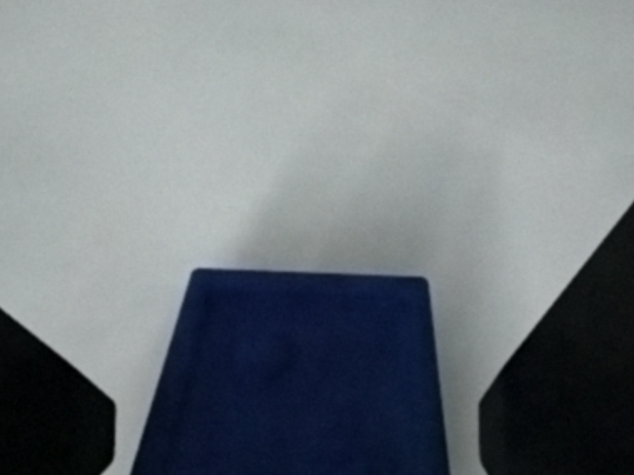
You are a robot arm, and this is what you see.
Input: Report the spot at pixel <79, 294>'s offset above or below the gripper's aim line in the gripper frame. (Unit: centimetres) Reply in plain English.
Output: Looking through the wrist camera, the vertical separation between the gripper's forward line and the spot at pixel <79, 294> is 0.4 centimeters up.
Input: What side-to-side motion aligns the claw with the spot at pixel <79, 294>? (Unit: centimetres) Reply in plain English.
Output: The lateral shift required before the jaws line up with the spot at pixel <79, 294> is 12.2 centimeters to the left.
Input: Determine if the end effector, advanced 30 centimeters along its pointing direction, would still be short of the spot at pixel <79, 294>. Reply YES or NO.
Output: NO.
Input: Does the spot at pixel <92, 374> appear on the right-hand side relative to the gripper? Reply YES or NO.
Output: NO.
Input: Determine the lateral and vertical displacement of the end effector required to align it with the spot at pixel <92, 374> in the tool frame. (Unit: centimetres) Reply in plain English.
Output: In the gripper frame, pointing the fingers straight at the spot at pixel <92, 374> calls for a shift of 10.0 centimeters to the left and 2.6 centimeters down.
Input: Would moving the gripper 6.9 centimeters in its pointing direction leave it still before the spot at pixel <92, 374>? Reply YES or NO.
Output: YES.
